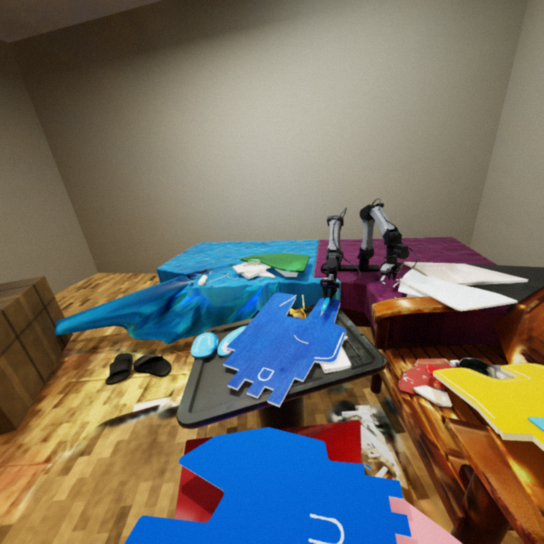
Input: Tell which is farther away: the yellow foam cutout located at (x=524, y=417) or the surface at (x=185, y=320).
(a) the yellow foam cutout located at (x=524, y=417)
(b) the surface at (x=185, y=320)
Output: (b)
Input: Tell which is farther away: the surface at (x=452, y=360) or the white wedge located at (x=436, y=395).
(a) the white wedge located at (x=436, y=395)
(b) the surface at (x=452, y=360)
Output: (b)
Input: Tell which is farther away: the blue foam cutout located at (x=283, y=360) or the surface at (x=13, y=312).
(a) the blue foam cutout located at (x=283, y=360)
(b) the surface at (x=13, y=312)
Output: (b)
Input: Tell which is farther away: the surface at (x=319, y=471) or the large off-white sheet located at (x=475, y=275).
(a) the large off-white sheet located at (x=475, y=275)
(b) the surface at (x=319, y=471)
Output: (a)
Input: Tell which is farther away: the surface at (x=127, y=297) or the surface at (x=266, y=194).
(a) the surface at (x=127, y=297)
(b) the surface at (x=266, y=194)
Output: (b)
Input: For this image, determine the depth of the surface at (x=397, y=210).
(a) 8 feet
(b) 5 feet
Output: (a)
